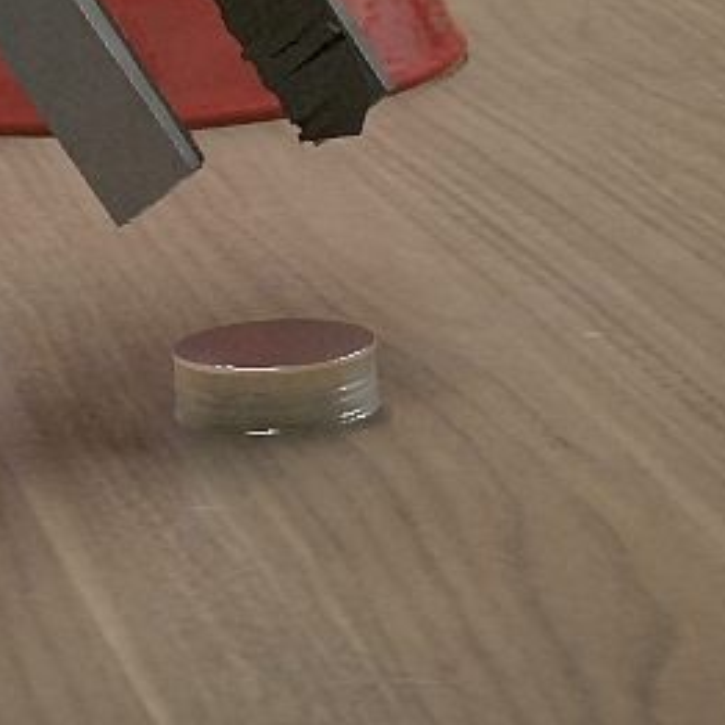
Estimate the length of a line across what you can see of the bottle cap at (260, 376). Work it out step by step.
Actual size ~ 3.6 cm
Edges: (177, 376), (376, 376)
Apparent size = 376 - 177 = 199 px
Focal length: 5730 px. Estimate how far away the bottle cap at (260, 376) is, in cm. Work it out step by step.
Depth = focal length * actual size / apparent size = 5730 * 3.6 / 199 = 103.7 cm
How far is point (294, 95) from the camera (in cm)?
108.2
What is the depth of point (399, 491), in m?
1.002
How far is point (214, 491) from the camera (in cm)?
100.9
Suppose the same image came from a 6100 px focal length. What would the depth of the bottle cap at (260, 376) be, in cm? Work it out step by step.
Depth = focal length * actual size / apparent size = 6100 * 3.6 / 199 = 110.4 cm
